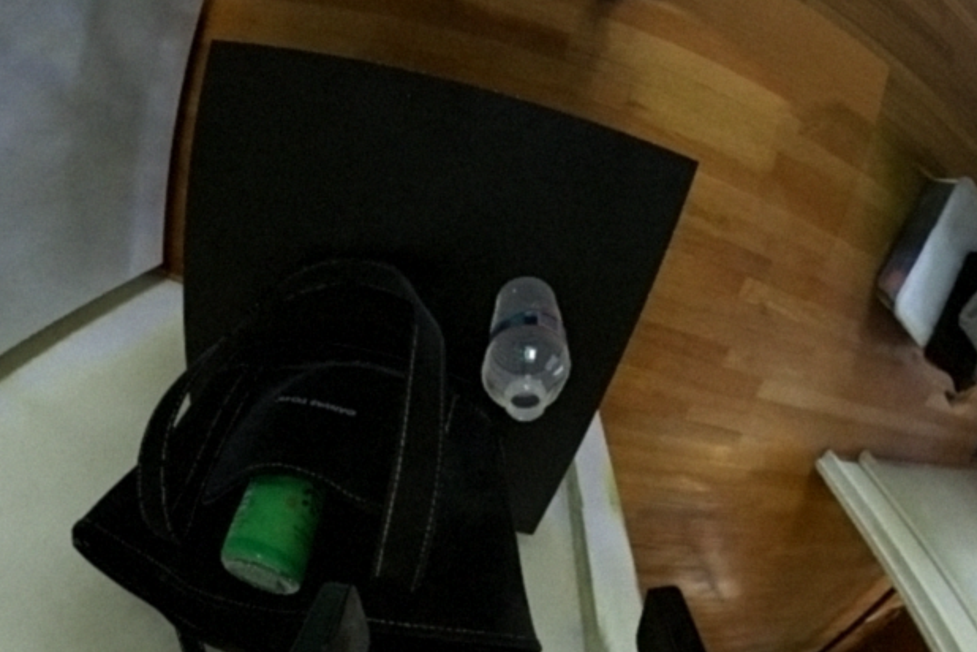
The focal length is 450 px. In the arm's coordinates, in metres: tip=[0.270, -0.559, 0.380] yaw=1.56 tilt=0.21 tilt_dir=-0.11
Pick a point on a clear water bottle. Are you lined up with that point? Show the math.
Clear water bottle: pixel (536, 380)
Where the gripper would land: (516, 229)
Offset right in the picture ≈ 0.016 m
Offset up in the picture ≈ -0.064 m
Picture right, in the arm's axes = (cos(yaw), sin(yaw)) = (cos(1.56), sin(1.56)) = (0.011, 1.000)
Picture up, in the arm's axes = (-sin(yaw), cos(yaw)) = (-1.000, 0.011)
Move = offset right × picture right + offset up × picture up = 0.016 × (0.011, 1.000) + (-0.064) × (-1.000, 0.011) = (0.064, 0.015) m
New position = tip + move = (0.270, -0.559) + (0.064, 0.015) = (0.334, -0.544) m
Distance to move = √(0.064² + 0.015²) = 0.066 m
Lined up (within 0.02 m)? 0.066 ≥ 0.02, so no
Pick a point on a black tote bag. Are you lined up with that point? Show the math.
Black tote bag: pixel (155, 526)
Where the gripper would land: (516, 229)
Offset right in the picture ≈ -0.287 m
Offset up in the picture ≈ -0.169 m
Picture right, in the arm's axes = (cos(yaw), sin(yaw)) = (cos(1.56), sin(1.56)) = (0.011, 1.000)
Picture up, in the arm's axes = (-sin(yaw), cos(yaw)) = (-1.000, 0.011)
Move = offset right × picture right + offset up × picture up = -0.287 × (0.011, 1.000) + (-0.169) × (-1.000, 0.011) = (0.166, -0.289) m
New position = tip + move = (0.270, -0.559) + (0.166, -0.289) = (0.436, -0.848) m
Distance to move = √(0.166² + (-0.289)²) = 0.333 m
Lined up (within 0.02 m)? 0.333 ≥ 0.02, so no
